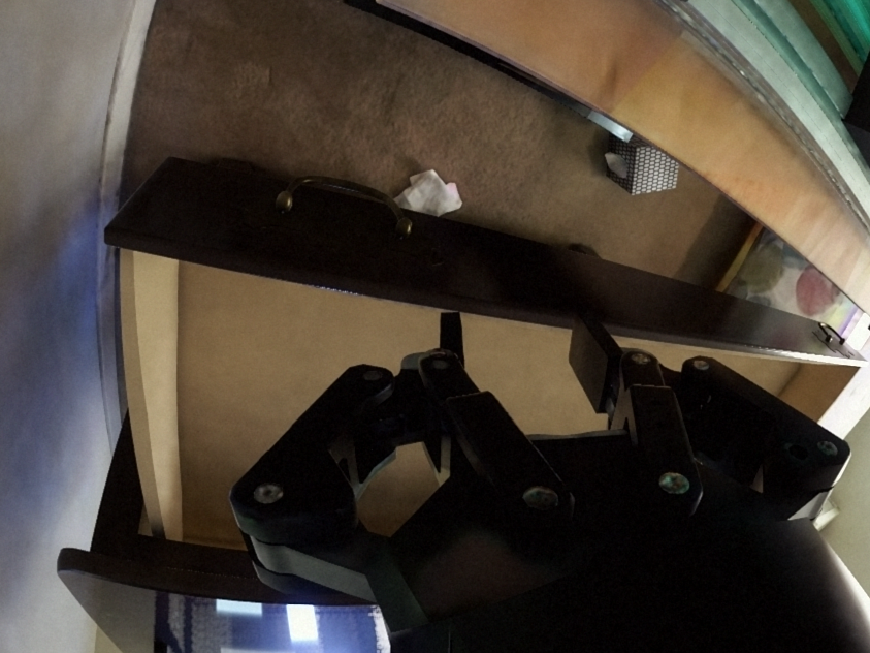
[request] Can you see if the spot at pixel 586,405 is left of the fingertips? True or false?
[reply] false
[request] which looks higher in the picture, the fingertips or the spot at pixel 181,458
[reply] the fingertips
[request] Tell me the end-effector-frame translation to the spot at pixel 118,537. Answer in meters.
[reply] left 0.259 metres / down 0.181 metres / forward 0.016 metres
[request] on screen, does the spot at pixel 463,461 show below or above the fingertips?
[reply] below
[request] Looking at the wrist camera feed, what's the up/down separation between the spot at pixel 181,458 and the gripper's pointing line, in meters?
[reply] down 0.181 metres
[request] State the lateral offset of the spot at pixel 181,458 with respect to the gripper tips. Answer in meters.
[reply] left 0.249 metres
